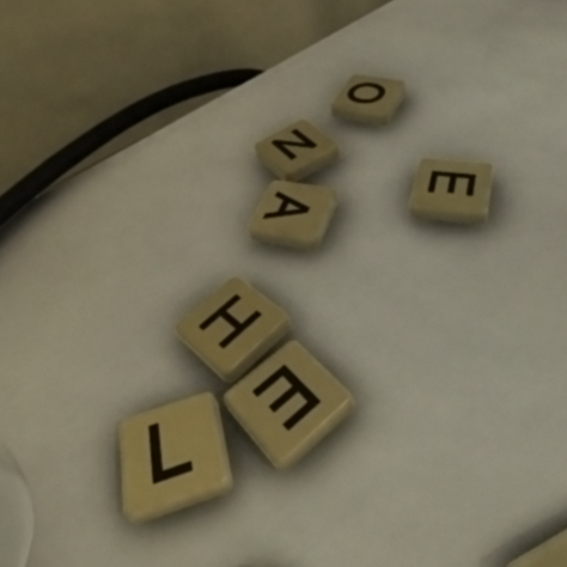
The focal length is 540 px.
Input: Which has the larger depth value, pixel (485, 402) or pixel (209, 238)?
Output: Pixel (209, 238)
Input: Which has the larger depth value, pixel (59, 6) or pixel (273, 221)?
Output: Pixel (59, 6)
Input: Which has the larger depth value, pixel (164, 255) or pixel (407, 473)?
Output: Pixel (164, 255)
